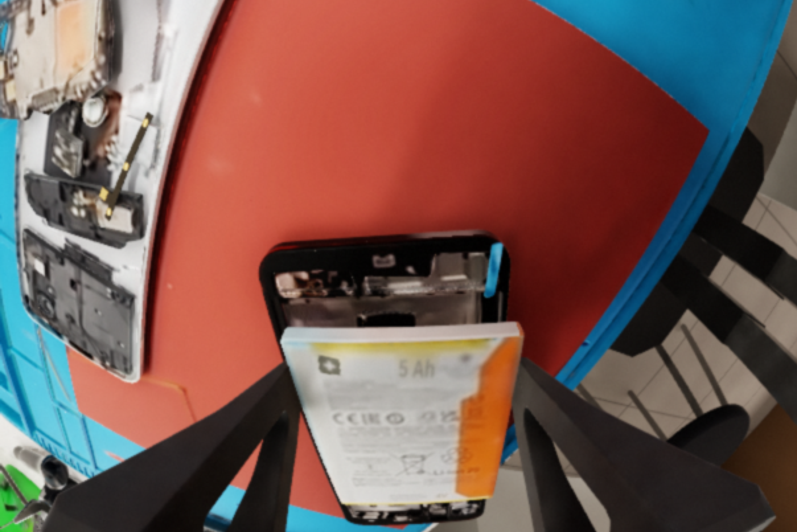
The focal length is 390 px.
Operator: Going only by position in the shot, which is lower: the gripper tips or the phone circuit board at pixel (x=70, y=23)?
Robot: The gripper tips.
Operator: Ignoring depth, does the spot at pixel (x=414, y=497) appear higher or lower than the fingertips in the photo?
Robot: Lower.
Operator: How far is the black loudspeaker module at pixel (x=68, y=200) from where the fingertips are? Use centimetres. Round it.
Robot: 13 cm.
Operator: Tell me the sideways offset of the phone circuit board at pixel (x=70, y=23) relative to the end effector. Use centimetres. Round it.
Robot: 10 cm to the left.
